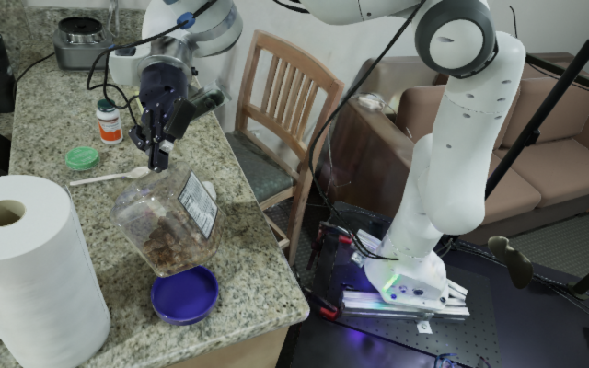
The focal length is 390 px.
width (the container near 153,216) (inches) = 6
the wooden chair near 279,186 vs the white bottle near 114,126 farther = wooden chair
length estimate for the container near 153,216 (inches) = 8
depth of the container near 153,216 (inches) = 22
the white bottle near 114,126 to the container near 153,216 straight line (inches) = 19
